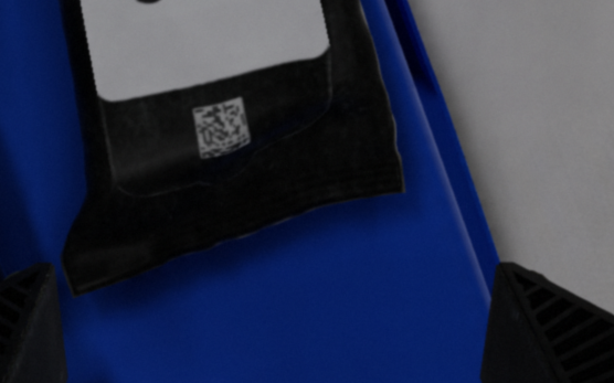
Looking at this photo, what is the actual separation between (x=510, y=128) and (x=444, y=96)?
26mm

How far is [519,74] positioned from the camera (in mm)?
324

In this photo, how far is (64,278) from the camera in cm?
22.4

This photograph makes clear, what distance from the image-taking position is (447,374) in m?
0.232

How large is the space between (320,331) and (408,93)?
0.067 meters

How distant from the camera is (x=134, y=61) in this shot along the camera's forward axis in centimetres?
20.2

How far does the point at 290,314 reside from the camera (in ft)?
0.753

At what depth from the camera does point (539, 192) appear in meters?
0.322

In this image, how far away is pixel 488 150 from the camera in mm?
321

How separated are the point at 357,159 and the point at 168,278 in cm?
5.7

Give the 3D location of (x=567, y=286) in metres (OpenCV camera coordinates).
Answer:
(0.092, 0.034, 0.320)

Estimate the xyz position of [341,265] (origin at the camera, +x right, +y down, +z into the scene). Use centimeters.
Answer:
(0.9, 1.9, 23.2)

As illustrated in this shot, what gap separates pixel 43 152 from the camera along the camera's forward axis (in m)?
0.226

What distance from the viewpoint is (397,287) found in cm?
23.3

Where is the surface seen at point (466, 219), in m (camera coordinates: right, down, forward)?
(0.054, 0.009, 0.304)

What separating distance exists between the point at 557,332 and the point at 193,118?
3.72 inches

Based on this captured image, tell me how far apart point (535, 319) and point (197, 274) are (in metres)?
0.104

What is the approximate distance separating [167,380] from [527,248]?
0.494 feet
